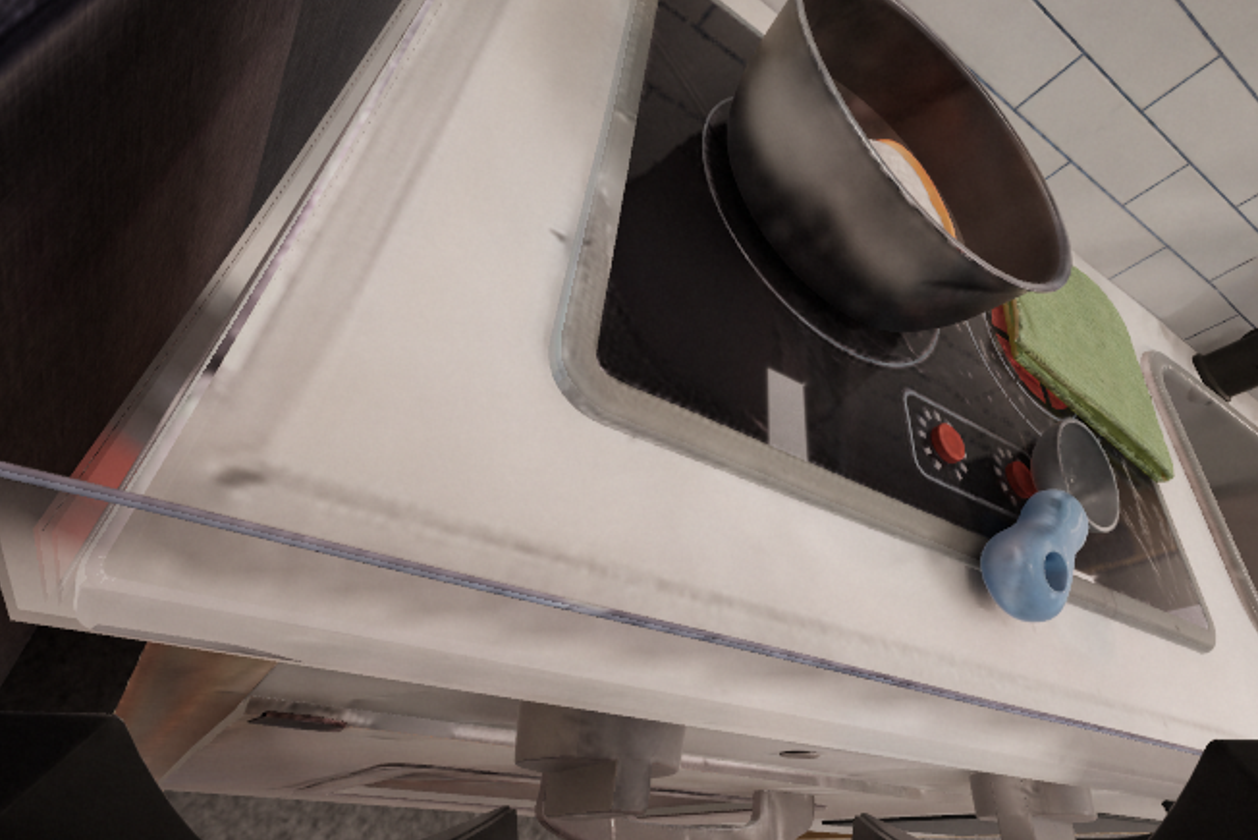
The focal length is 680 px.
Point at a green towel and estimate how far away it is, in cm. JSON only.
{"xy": [1067, 325], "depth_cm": 30.2}
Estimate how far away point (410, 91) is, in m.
0.149
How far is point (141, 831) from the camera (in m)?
0.050
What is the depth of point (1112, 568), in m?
0.236
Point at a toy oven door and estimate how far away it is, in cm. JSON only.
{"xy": [315, 757], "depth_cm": 24.1}
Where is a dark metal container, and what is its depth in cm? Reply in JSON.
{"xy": [832, 26], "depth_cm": 22.8}
